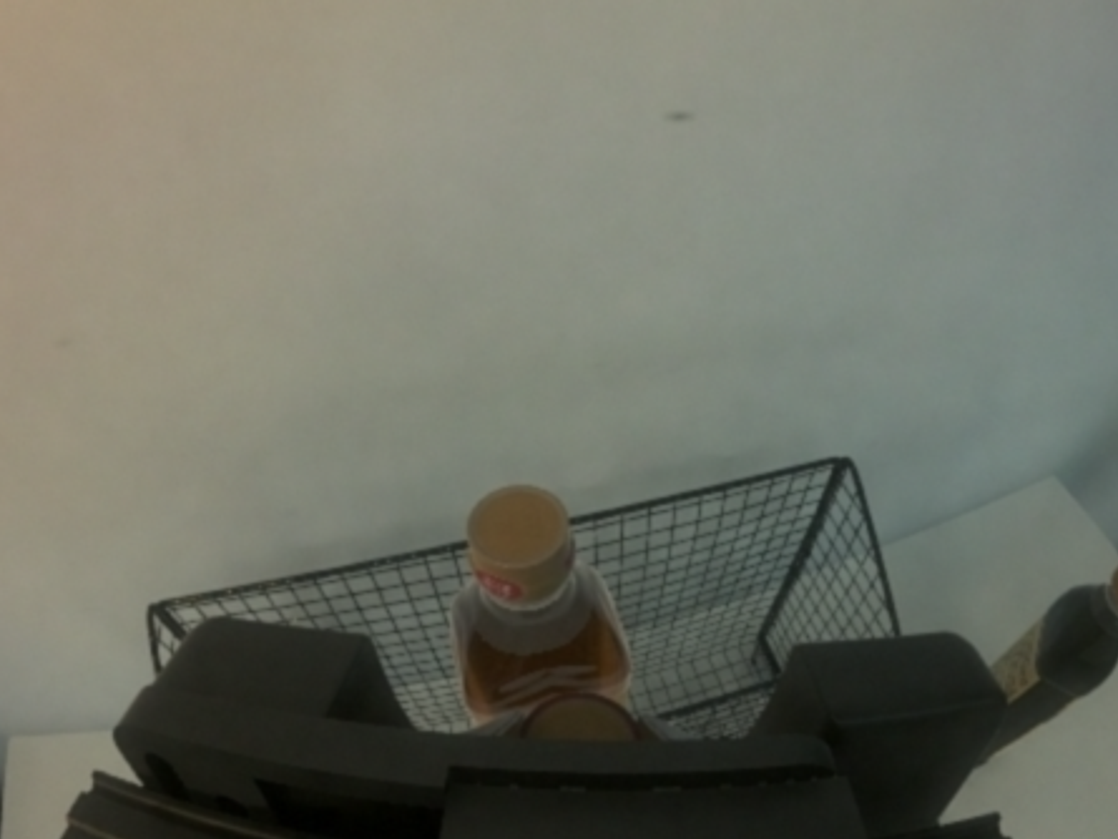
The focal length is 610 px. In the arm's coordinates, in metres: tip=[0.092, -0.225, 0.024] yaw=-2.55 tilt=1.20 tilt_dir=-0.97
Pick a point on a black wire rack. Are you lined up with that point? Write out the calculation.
Black wire rack: at (739, 694)
Spot straight below the gripper: (577, 739)
Gap right in the image: about 0.069 m
Gap up in the image: about 0.045 m
Image right, in the arm's axes = (cos(yaw), sin(yaw)) = (cos(-2.55), sin(-2.55)) = (-0.830, -0.558)
Image up, in the arm's axes = (-sin(yaw), cos(yaw)) = (0.558, -0.830)
Move = gap right * image right + gap up * image up = 0.069 * (-0.830, -0.558) + 0.045 * (0.558, -0.830) = (-0.032, -0.076) m
Target = tip + move = (0.092, -0.225) + (-0.032, -0.076) = (0.060, -0.301) m
Distance to move = sqrt((-0.032)^2 + (-0.076)^2) = 0.082 m
Lined up (within 0.02 m)? 0.082 >= 0.02, so no
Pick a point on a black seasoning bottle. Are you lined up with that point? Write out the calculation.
Black seasoning bottle: at (1074, 644)
Spot straight below the gripper: (577, 739)
Gap right in the image: about 0.282 m
Gap up in the image: about 0.054 m
Image right, in the arm's axes = (cos(yaw), sin(yaw)) = (cos(-2.55), sin(-2.55)) = (-0.830, -0.558)
Image up, in the arm's axes = (-sin(yaw), cos(yaw)) = (0.558, -0.830)
Move = gap right * image right + gap up * image up = 0.282 * (-0.830, -0.558) + 0.054 * (0.558, -0.830) = (-0.204, -0.202) m
Target = tip + move = (0.092, -0.225) + (-0.204, -0.202) = (-0.112, -0.427) m
Distance to move = sqrt((-0.204)^2 + (-0.202)^2) = 0.287 m
Lined up (within 0.02 m)? 0.287 >= 0.02, so no
